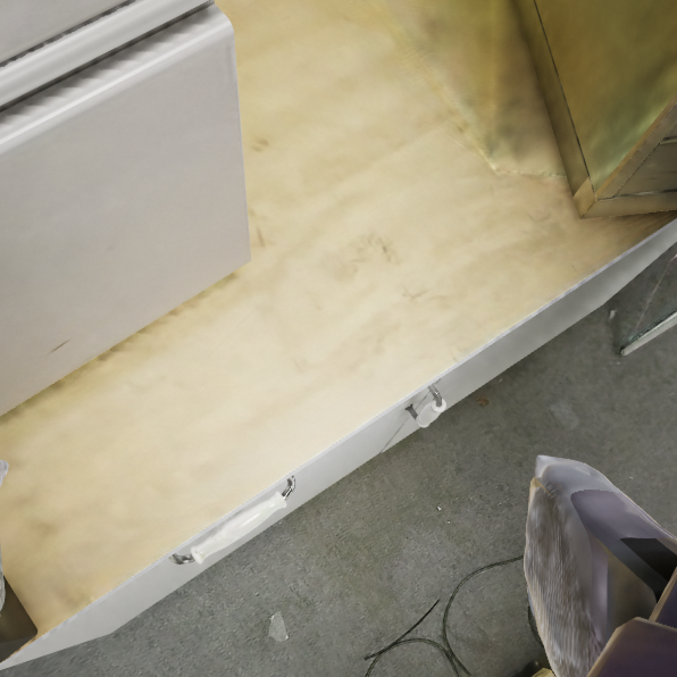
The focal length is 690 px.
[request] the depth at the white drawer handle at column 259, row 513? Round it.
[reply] 25 inches.
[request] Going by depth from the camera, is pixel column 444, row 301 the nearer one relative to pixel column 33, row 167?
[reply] No.
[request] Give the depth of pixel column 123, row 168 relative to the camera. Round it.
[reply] 15 inches.
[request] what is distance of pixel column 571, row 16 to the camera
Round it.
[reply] 26 inches.
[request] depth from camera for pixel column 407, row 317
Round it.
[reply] 25 inches.
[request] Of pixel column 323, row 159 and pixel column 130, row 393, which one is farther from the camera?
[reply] Pixel column 323, row 159.
